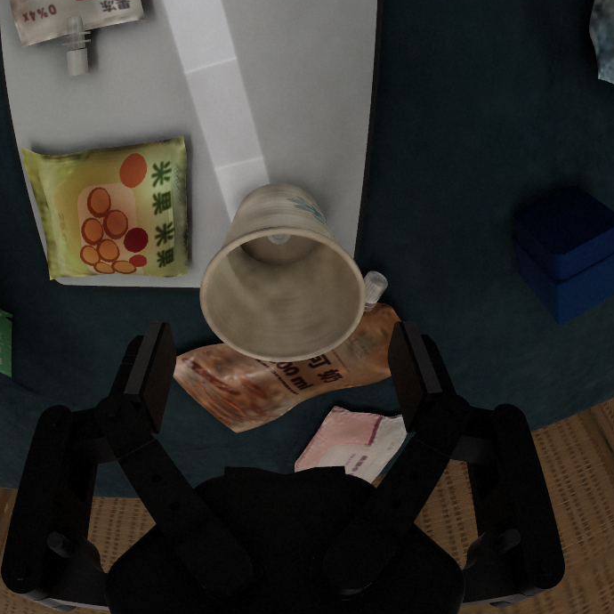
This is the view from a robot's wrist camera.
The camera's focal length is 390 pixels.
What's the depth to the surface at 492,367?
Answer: roughly 34.6cm
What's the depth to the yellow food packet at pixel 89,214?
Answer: roughly 19.1cm
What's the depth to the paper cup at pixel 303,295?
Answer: roughly 22.0cm
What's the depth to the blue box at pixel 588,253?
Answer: roughly 19.4cm
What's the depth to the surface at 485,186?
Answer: roughly 23.1cm
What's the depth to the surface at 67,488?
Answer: roughly 8.4cm
